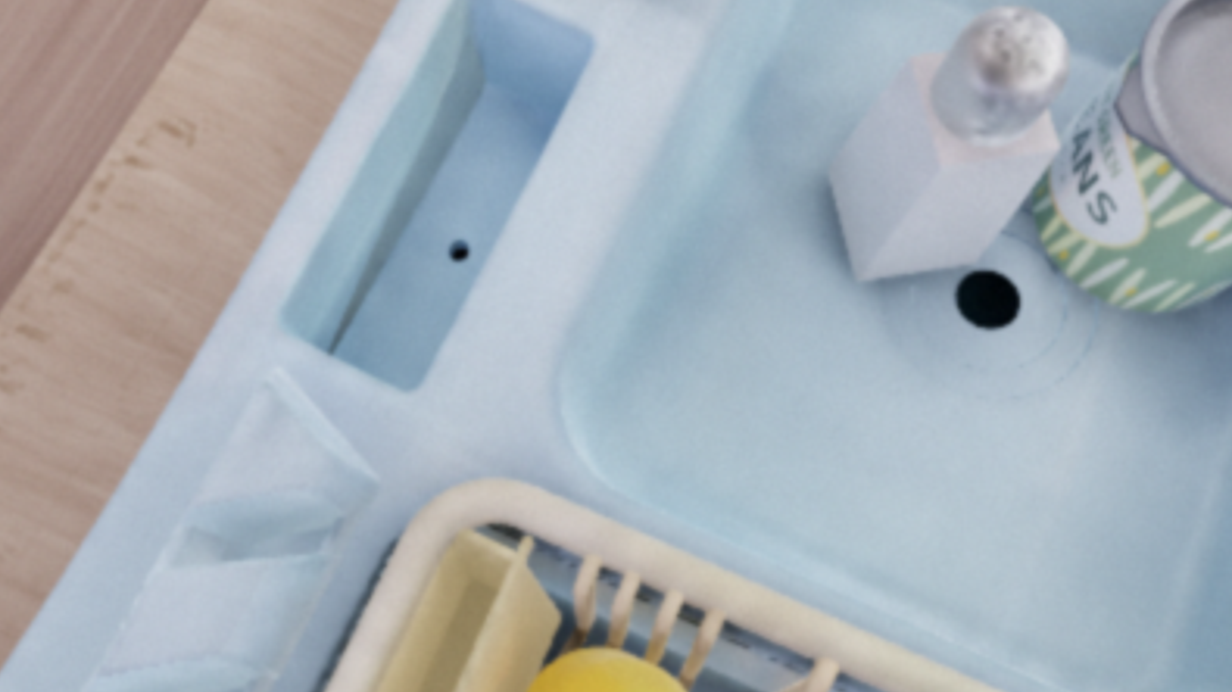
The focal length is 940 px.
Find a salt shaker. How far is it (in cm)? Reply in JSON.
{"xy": [940, 141], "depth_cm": 20.7}
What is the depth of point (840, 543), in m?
0.243
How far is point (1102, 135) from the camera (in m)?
0.230
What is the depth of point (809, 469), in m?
0.247
